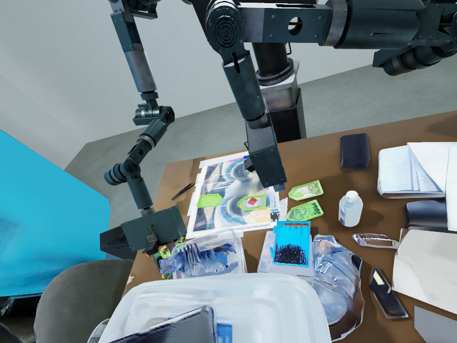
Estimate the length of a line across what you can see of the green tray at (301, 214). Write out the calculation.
Physical size ≈ 9.0 cm
Edges: (287, 218), (319, 206)
Apparent size = √((319 − 287)² + (218 − 206)²) = 34 px
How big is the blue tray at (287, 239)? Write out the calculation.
Physical size ≈ 11.2 cm
Edges: (289, 265), (290, 220)
Apparent size = √((290 − 289)² + (265 − 220)²) = 45 px
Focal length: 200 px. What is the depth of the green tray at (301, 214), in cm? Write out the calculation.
Distance = focal length × physical size ÷ apparent size = 200 × 9.0 ÷ 34 = 52.9 cm
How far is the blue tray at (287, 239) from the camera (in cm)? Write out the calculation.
Distance = focal length × physical size ÷ apparent size = 200 × 11.2 ÷ 45 = 49.8 cm
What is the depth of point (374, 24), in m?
0.251
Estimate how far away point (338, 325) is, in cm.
33.7
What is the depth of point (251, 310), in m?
0.268
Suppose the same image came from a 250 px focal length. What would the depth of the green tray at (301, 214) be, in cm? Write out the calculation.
Distance = focal length × physical size ÷ apparent size = 250 × 9.0 ÷ 34 = 66.2 cm
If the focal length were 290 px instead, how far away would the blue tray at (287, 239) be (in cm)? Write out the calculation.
Distance = focal length × physical size ÷ apparent size = 290 × 11.2 ÷ 45 = 72.2 cm
